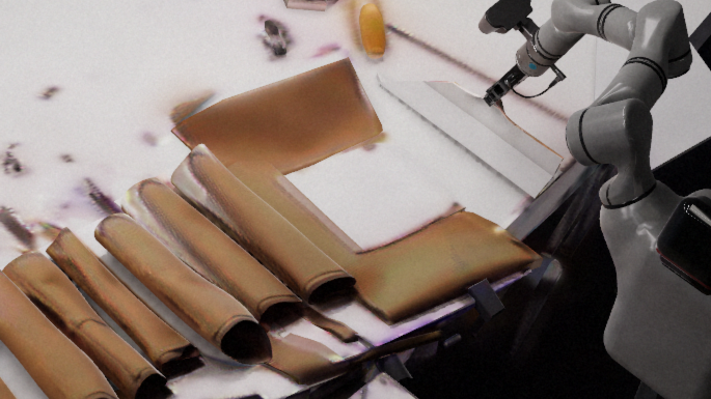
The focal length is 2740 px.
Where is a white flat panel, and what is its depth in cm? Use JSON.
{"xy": [499, 142], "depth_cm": 451.2}
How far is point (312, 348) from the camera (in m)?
4.116
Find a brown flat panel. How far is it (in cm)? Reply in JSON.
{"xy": [403, 266], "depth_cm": 430.0}
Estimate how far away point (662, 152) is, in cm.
462.5
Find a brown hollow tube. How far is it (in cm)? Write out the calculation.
Pixel: (50, 372)
Opposite edges: (32, 378), (70, 340)
Span in the image = sqrt((70 - 32)^2 + (378 - 340)^2) = 54 px
True span ≈ 7.8 cm
Distance = focal length * true span / span in the image = 2740 * 7.8 / 54 = 395.8 cm
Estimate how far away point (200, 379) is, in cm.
407.1
